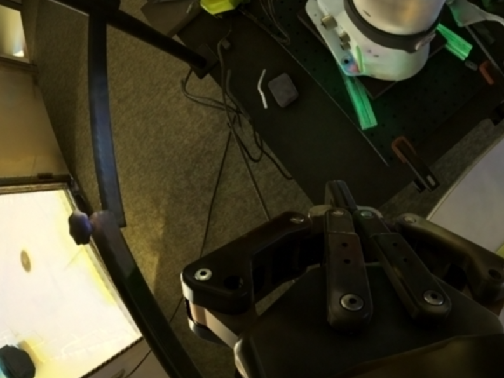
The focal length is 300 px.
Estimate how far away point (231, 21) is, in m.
0.534
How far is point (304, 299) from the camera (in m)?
0.080
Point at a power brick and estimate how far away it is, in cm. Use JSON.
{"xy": [285, 89], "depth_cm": 50.2}
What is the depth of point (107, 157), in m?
0.284
